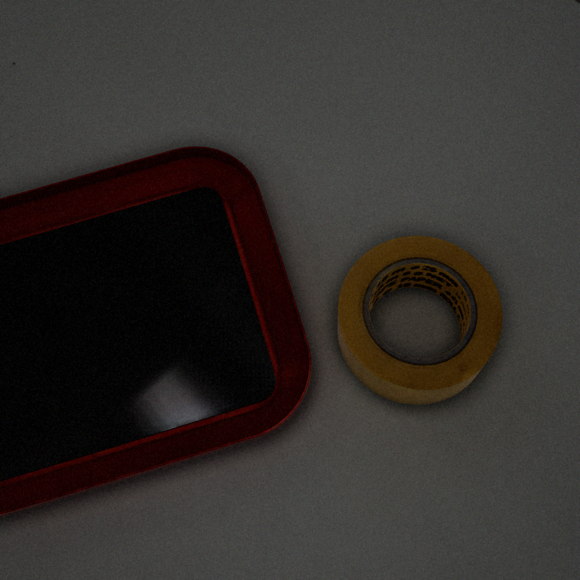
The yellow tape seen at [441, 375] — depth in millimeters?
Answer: 195 millimeters
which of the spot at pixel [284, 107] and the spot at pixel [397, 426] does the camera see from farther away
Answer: the spot at pixel [284, 107]
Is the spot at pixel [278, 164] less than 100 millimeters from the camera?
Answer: no
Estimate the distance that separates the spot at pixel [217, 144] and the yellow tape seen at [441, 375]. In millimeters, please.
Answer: 101 millimeters
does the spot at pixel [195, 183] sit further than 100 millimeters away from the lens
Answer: yes
